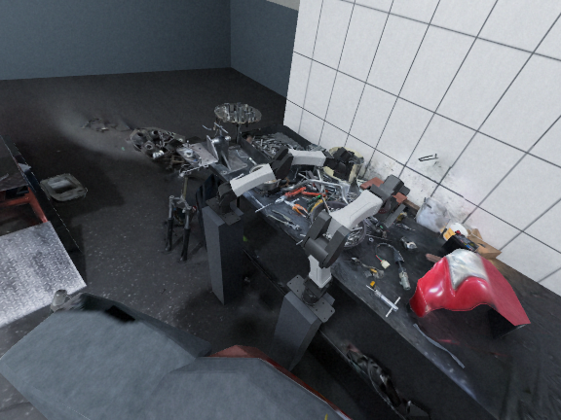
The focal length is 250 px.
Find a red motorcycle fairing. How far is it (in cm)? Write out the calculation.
Position in the image: (459, 288)
Edges: (422, 277), (522, 307)
Span in the image = √((522 − 422)² + (307 − 277)²) = 104 px
True span ≈ 38.7 cm
Distance = focal length × true span ÷ span in the image = 250 × 38.7 ÷ 104 = 93.0 cm
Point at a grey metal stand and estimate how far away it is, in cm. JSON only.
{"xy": [220, 150], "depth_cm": 138.6}
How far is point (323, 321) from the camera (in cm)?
87.6
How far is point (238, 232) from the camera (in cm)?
125.6
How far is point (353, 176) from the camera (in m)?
1.470
